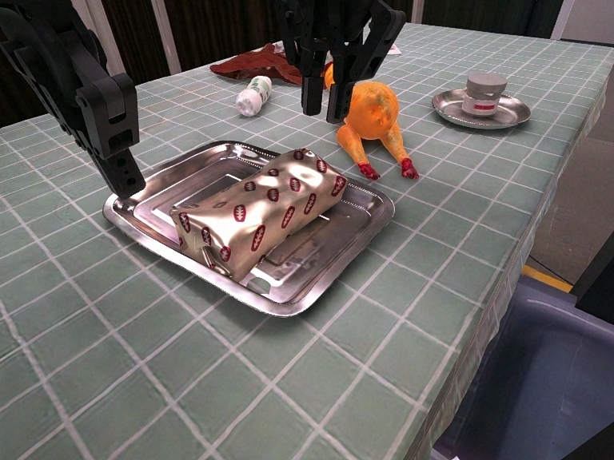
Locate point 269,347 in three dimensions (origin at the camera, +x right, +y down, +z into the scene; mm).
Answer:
(-26, 82, 240)

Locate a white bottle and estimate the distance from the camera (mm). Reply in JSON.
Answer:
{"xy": [257, 87], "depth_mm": 545}

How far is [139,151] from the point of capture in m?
0.462

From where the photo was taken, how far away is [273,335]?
247 millimetres

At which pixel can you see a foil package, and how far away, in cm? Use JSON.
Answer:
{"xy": [309, 184], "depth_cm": 33.2}

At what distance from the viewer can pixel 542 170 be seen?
0.402 metres

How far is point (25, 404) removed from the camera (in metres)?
0.216

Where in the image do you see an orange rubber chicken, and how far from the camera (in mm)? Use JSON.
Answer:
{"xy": [366, 104], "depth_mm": 421}

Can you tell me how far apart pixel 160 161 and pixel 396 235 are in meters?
0.307

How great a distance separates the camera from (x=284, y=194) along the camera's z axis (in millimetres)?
313

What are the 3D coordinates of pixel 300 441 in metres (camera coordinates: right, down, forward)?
(-0.004, 0.119, 0.196)

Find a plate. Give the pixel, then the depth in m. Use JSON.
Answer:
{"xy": [450, 109], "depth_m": 0.539}

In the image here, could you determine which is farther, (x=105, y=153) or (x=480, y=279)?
(x=480, y=279)

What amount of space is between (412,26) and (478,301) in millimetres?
995

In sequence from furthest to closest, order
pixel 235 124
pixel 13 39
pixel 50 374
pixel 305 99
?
pixel 235 124
pixel 305 99
pixel 50 374
pixel 13 39

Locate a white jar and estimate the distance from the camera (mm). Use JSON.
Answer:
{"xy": [473, 107], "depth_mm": 508}

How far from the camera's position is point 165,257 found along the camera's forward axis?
29.1 cm

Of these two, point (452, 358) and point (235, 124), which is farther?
point (235, 124)

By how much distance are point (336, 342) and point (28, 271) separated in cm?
27.2

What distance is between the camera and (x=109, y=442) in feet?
0.649

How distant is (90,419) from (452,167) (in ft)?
1.350

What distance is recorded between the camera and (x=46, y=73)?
0.183m
